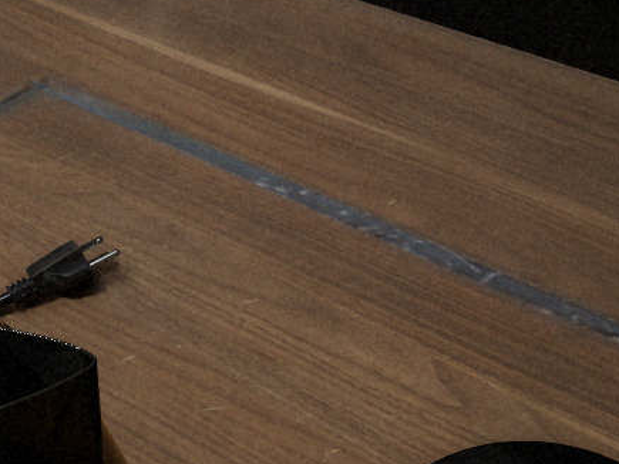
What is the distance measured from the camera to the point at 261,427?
0.532m

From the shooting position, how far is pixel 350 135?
751 mm

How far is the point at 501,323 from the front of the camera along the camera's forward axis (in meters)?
0.582

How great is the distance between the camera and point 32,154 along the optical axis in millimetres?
756

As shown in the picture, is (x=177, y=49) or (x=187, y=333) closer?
(x=187, y=333)

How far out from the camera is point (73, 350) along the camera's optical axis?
292 mm

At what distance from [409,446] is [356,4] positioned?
1.715ft

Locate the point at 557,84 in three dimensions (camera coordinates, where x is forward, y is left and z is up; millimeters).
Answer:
(793, -202, 120)

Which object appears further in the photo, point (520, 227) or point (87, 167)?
point (87, 167)

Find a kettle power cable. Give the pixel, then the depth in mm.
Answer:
(50,276), 615 mm

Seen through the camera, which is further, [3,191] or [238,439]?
[3,191]

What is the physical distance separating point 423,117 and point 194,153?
0.589ft

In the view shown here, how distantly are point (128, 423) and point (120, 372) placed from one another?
0.041 metres

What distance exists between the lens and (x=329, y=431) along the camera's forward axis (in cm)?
52.6

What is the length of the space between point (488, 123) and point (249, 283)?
24.9cm

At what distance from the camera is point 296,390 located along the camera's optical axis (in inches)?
21.70

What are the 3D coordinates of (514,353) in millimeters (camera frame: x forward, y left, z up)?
(562, -119, -71)

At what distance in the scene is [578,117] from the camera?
0.753 meters
